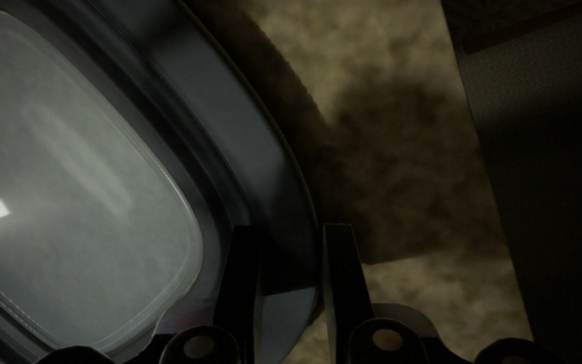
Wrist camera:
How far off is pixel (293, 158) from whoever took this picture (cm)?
10.1 cm

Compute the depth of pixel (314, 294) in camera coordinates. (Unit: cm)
11.1 cm

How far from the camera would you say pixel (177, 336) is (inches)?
2.6 in

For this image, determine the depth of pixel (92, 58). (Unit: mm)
107 mm

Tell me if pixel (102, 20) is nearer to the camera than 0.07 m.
no

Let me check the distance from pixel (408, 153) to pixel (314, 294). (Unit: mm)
45 mm

